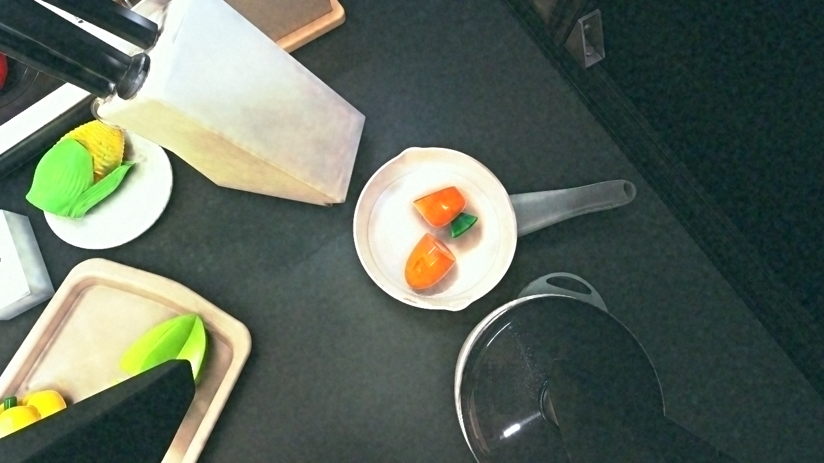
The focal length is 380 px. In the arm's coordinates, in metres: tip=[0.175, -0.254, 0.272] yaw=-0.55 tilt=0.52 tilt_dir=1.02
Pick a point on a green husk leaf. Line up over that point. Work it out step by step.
Green husk leaf: at (56, 190)
Spot straight below the gripper: (398, 340)
Offset right in the image: about -0.241 m
Offset up in the image: about 0.104 m
Image right, in the arm's axes = (cos(yaw), sin(yaw)) = (cos(-0.55), sin(-0.55)) = (0.853, -0.523)
Image up, in the arm's axes = (-sin(yaw), cos(yaw)) = (0.523, 0.853)
Move = offset right * image right + offset up * image up = -0.241 * (0.853, -0.523) + 0.104 * (0.523, 0.853) = (-0.151, 0.215) m
Target = tip + move = (0.175, -0.254) + (-0.151, 0.215) = (0.024, -0.039) m
Distance to move = sqrt((-0.151)^2 + 0.215^2) = 0.263 m
Already lined up (within 0.02 m)? 0.263 >= 0.02, so no
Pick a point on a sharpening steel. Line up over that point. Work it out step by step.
Sharpening steel: at (47, 23)
Spot straight below the gripper: (398, 340)
Offset right in the image: about -0.137 m
Offset up in the image: about 0.131 m
Image right, in the arm's axes = (cos(yaw), sin(yaw)) = (cos(-0.55), sin(-0.55)) = (0.853, -0.523)
Image up, in the arm's axes = (-sin(yaw), cos(yaw)) = (0.523, 0.853)
Move = offset right * image right + offset up * image up = -0.137 * (0.853, -0.523) + 0.131 * (0.523, 0.853) = (-0.048, 0.183) m
Target = tip + move = (0.175, -0.254) + (-0.048, 0.183) = (0.127, -0.071) m
Distance to move = sqrt((-0.048)^2 + 0.183^2) = 0.189 m
Already lined up (within 0.02 m)? 0.189 >= 0.02, so no
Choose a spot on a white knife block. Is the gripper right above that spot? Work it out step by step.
White knife block: at (196, 79)
Spot straight below the gripper: (398, 340)
Offset right in the image: about -0.100 m
Offset up in the image: about 0.134 m
Image right, in the arm's axes = (cos(yaw), sin(yaw)) = (cos(-0.55), sin(-0.55)) = (0.853, -0.523)
Image up, in the arm's axes = (-sin(yaw), cos(yaw)) = (0.523, 0.853)
Move = offset right * image right + offset up * image up = -0.100 * (0.853, -0.523) + 0.134 * (0.523, 0.853) = (-0.015, 0.167) m
Target = tip + move = (0.175, -0.254) + (-0.015, 0.167) = (0.160, -0.087) m
Distance to move = sqrt((-0.015)^2 + 0.167^2) = 0.168 m
Lined up (within 0.02 m)? 0.168 >= 0.02, so no
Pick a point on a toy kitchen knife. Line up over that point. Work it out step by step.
Toy kitchen knife: at (121, 19)
Spot straight below the gripper: (398, 340)
Offset right in the image: about -0.123 m
Offset up in the image: about 0.149 m
Image right, in the arm's axes = (cos(yaw), sin(yaw)) = (cos(-0.55), sin(-0.55)) = (0.853, -0.523)
Image up, in the arm's axes = (-sin(yaw), cos(yaw)) = (0.523, 0.853)
Move = offset right * image right + offset up * image up = -0.123 * (0.853, -0.523) + 0.149 * (0.523, 0.853) = (-0.027, 0.191) m
Target = tip + move = (0.175, -0.254) + (-0.027, 0.191) = (0.148, -0.063) m
Distance to move = sqrt((-0.027)^2 + 0.191^2) = 0.193 m
Already lined up (within 0.02 m)? 0.193 >= 0.02, so no
